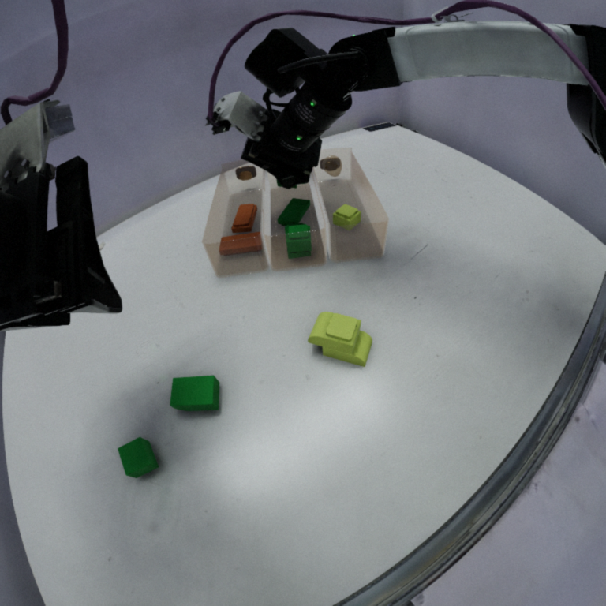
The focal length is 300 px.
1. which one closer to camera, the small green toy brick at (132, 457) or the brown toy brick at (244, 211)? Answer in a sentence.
Measured from the camera, the closer of the small green toy brick at (132, 457) and the brown toy brick at (244, 211) is the small green toy brick.
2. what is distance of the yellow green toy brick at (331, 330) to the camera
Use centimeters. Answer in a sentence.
The yellow green toy brick at (331, 330) has a depth from the camera of 29.2 centimetres.
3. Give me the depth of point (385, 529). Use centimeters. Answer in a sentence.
Along the camera's viewing axis, point (385, 529) is 20.6 centimetres out.
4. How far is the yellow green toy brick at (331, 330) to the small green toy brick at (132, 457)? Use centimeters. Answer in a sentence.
A string stretched from the yellow green toy brick at (331, 330) to the small green toy brick at (132, 457) would measure 24.1 centimetres.
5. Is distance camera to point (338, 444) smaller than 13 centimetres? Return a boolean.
false
